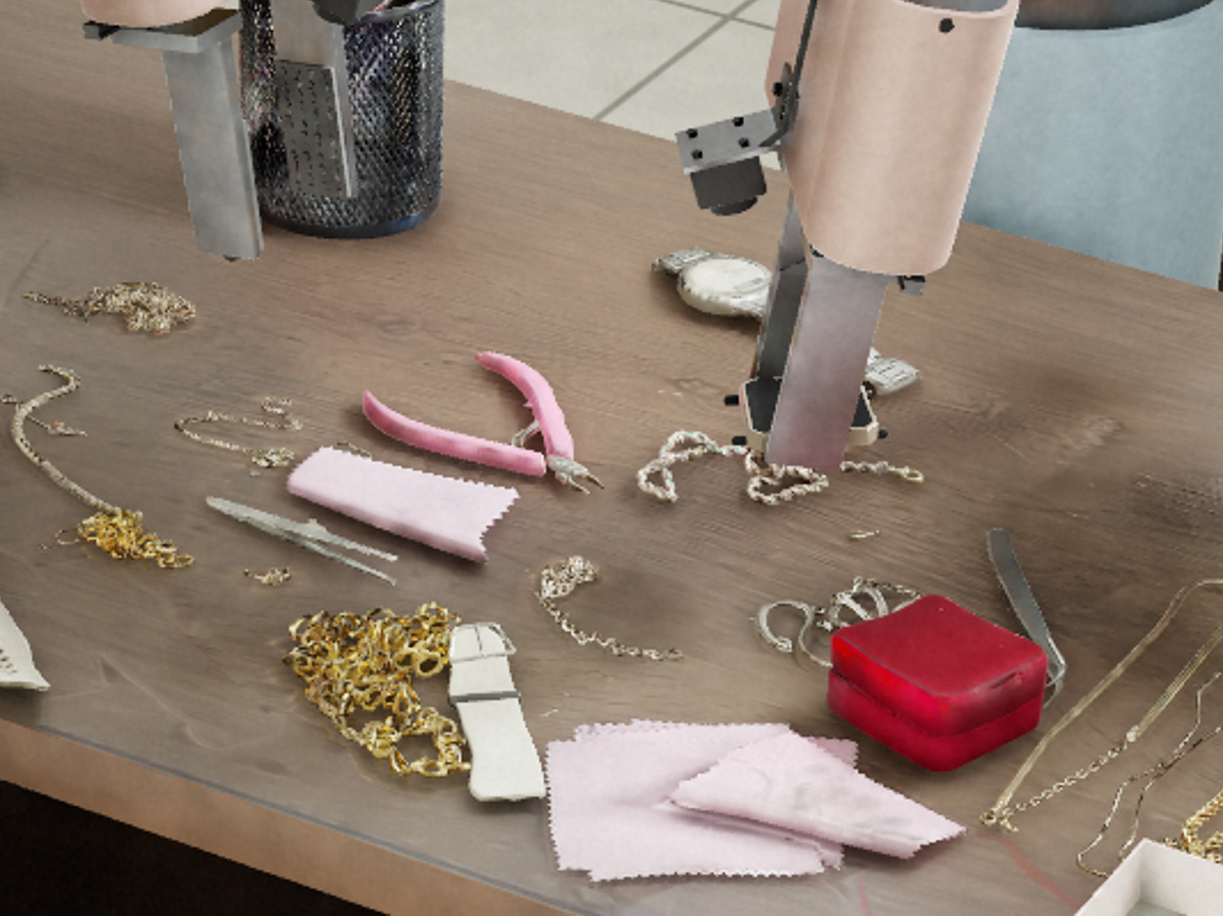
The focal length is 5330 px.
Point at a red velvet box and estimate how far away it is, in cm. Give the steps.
Position in the image: (928, 682)
Edges: (835, 631), (1029, 731)
Size in pixels = sqrt((1029 - 835)^2 + (731 - 631)^2) = 218 px
Actual size ≈ 7.3 cm
Distance = focal length * actual size / size in pixels = 5330 * 7.3 / 218 = 178.5 cm
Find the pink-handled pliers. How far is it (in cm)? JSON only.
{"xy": [551, 416], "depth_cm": 194.8}
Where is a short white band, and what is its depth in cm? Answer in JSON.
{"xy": [480, 712], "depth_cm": 177.8}
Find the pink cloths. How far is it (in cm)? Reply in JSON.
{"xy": [622, 800], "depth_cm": 173.5}
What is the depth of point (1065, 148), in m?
2.13
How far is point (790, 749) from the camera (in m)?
1.76
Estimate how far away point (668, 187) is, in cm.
213.6
